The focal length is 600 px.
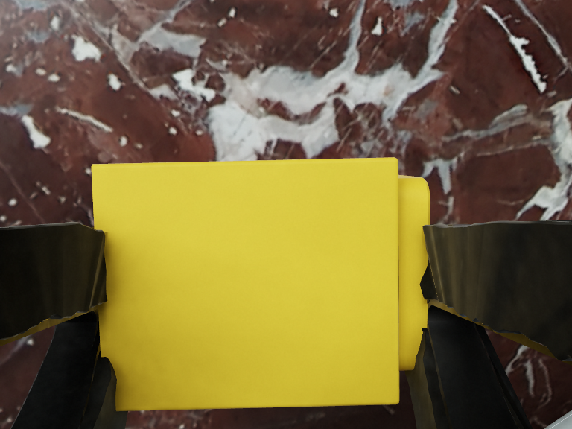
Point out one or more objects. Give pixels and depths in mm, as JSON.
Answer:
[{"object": "yellow toy brick", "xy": [247, 328], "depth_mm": 76}]

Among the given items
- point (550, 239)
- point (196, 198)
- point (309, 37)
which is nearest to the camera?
point (550, 239)

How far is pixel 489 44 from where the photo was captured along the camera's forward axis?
0.180 m

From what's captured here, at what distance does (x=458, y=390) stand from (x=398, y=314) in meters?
0.011

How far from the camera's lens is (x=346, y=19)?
0.575 feet

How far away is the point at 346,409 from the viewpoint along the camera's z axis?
0.194 m

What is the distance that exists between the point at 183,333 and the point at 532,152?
0.480 ft

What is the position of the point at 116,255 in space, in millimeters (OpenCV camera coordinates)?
(-21, 5, 75)

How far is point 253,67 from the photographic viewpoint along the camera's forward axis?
17.5 cm

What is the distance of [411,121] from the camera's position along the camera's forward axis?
0.181 m

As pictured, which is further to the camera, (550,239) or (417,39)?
(417,39)

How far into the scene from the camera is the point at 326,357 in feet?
0.250

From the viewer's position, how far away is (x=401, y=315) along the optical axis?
0.258ft

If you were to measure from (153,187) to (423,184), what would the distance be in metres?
0.035

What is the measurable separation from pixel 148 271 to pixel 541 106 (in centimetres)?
15.1

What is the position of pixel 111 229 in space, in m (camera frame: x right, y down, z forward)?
(-0.022, 0.002, 0.075)

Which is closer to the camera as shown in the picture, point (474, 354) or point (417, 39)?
point (474, 354)

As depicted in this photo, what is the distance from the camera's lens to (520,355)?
0.196 metres
